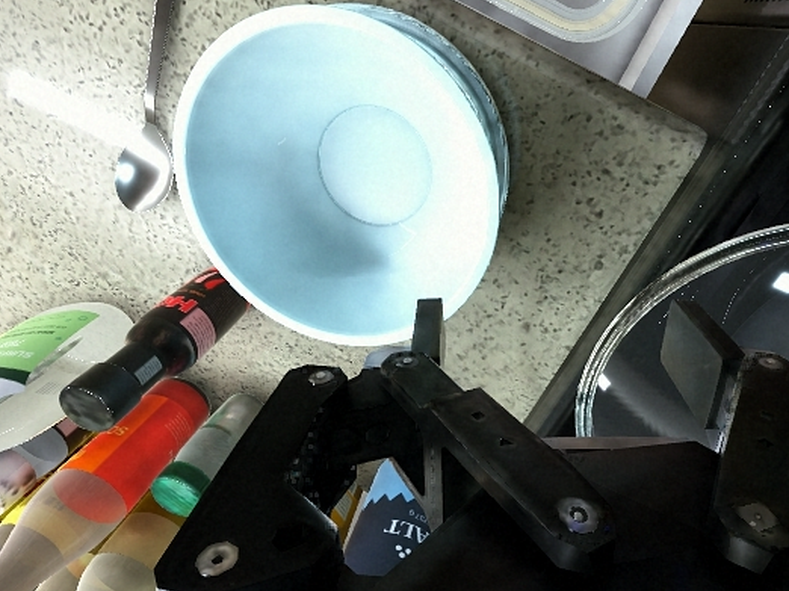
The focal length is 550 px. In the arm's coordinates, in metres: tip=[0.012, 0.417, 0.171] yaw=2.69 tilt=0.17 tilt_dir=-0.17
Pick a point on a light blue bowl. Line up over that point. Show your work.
Light blue bowl: at (357, 115)
Going straight down, the gripper lands at: (557, 160)
Offset right in the image: about -0.131 m
Offset up in the image: about 0.024 m
Image right, in the arm's axes = (cos(yaw), sin(yaw)) = (cos(2.69), sin(2.69)) = (-0.900, 0.436)
Image up, in the arm's axes = (-sin(yaw), cos(yaw)) = (-0.436, -0.900)
Move = offset right * image right + offset up * image up = -0.131 * (-0.900, 0.436) + 0.024 * (-0.436, -0.900) = (0.107, -0.079) m
Goal = tip + move = (0.012, 0.417) + (0.107, -0.079) = (0.119, 0.338) m
Distance to move = sqrt(0.107^2 + (-0.079)^2) = 0.133 m
Lined up before moving (within 0.02 m)? 0.133 >= 0.02, so no
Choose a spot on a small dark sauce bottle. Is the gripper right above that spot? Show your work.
Small dark sauce bottle: at (182, 322)
Going straight down, the gripper lands at: (557, 160)
Offset right in the image: about -0.240 m
Offset up in the image: about -0.098 m
Image right, in the arm's axes = (cos(yaw), sin(yaw)) = (cos(2.69), sin(2.69)) = (-0.900, 0.436)
Image up, in the arm's axes = (-sin(yaw), cos(yaw)) = (-0.436, -0.900)
Move = offset right * image right + offset up * image up = -0.240 * (-0.900, 0.436) + (-0.098) * (-0.436, -0.900) = (0.259, -0.016) m
Goal = tip + move = (0.012, 0.417) + (0.259, -0.016) = (0.271, 0.401) m
Distance to move = sqrt(0.259^2 + (-0.016)^2) = 0.259 m
Lined up (within 0.02 m)? 0.259 >= 0.02, so no
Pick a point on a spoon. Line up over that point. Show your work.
Spoon: at (142, 151)
Going straight down, the gripper lands at: (557, 160)
Offset right in the image: about -0.296 m
Offset up in the image: about -0.006 m
Image right, in the arm's axes = (cos(yaw), sin(yaw)) = (cos(2.69), sin(2.69)) = (-0.900, 0.436)
Image up, in the arm's axes = (-sin(yaw), cos(yaw)) = (-0.436, -0.900)
Move = offset right * image right + offset up * image up = -0.296 * (-0.900, 0.436) + (-0.006) * (-0.436, -0.900) = (0.269, -0.124) m
Goal = tip + move = (0.012, 0.417) + (0.269, -0.124) = (0.281, 0.293) m
Distance to move = sqrt(0.269^2 + (-0.124)^2) = 0.296 m
Lined up before moving (within 0.02 m)? 0.296 >= 0.02, so no
